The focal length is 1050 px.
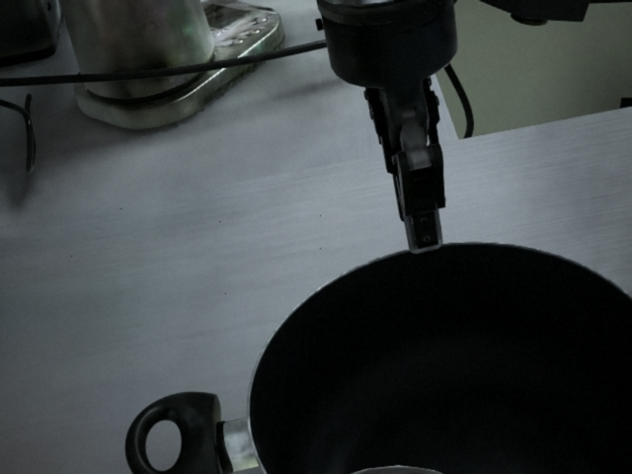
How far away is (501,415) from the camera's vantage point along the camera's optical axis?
70.6 centimetres

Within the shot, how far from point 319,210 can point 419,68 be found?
0.359 metres

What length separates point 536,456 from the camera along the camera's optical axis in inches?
26.55

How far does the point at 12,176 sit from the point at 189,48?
219mm

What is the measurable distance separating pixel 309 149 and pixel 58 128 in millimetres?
289

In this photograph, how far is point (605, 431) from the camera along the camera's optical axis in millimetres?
676

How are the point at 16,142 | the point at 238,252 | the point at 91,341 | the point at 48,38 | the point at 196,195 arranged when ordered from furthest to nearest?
1. the point at 48,38
2. the point at 16,142
3. the point at 196,195
4. the point at 238,252
5. the point at 91,341

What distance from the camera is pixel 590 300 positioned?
0.664m

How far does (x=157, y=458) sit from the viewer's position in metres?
0.736

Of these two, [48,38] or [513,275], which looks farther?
[48,38]

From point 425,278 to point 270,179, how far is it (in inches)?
11.73

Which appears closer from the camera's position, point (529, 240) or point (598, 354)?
point (598, 354)

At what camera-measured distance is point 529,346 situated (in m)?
0.724

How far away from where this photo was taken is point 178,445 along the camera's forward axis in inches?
29.20

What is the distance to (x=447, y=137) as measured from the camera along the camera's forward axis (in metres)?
0.972

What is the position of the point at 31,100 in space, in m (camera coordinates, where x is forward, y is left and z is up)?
(1.156, 0.313, 0.150)

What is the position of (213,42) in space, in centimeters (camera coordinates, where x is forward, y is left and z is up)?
(111.7, 10.9, 20.6)
